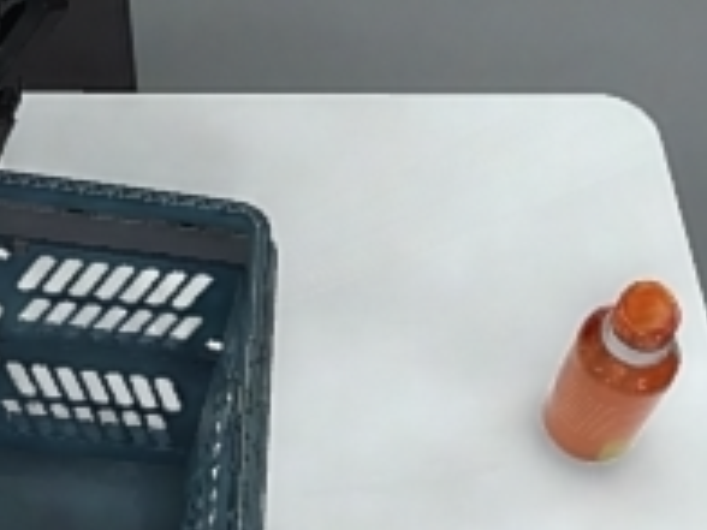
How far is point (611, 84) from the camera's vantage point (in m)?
2.53

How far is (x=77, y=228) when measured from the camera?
1.04m

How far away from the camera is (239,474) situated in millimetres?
945

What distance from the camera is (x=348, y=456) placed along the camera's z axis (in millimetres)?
1260

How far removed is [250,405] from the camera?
967mm

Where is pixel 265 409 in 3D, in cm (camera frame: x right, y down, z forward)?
(-4.1, 6.7, 98.9)

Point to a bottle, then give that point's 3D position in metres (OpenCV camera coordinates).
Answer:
[618, 383], at (0.153, 0.069, 1.214)

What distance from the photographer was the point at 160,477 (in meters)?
1.22

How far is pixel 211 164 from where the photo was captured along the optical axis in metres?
1.36

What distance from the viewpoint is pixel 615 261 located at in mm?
1385
